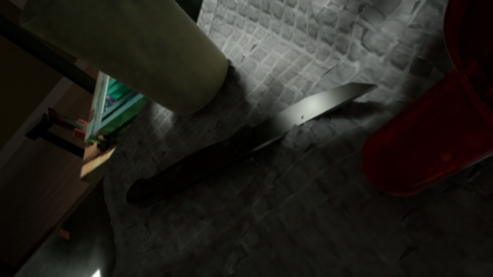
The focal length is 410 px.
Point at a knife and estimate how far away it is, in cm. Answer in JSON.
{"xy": [325, 102], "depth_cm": 21.1}
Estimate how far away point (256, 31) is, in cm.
30.2
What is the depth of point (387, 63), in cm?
20.5
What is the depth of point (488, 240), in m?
0.14
